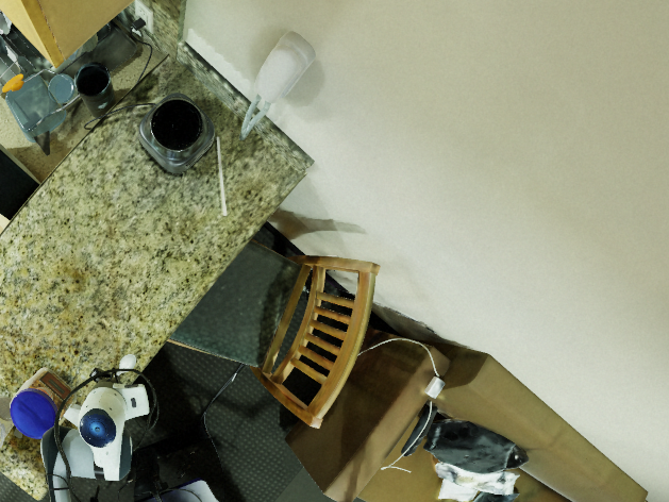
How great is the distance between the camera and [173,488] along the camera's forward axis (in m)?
1.274

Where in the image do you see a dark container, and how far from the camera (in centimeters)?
(166,128), 98.5 centimeters

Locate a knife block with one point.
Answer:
[3,193]

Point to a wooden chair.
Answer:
[260,314]

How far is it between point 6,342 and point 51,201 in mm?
381

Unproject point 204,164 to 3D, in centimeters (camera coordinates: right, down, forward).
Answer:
(-33.3, -21.7, 112.0)

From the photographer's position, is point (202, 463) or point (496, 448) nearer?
point (496, 448)

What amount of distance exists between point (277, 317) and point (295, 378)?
77.4cm

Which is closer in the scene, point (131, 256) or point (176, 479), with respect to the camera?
point (131, 256)

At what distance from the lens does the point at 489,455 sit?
5.792 feet

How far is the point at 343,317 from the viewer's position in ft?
4.195

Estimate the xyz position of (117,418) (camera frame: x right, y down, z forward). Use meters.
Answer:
(-0.388, 0.311, 0.728)

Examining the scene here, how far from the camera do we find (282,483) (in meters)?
2.150

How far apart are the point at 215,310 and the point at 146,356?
1.284 feet

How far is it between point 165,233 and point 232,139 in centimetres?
29.8

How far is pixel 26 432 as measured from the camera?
2.621ft

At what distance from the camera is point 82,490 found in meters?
1.803

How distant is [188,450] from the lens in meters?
1.998

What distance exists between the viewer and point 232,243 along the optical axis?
1143mm

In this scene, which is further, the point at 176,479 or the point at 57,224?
the point at 176,479
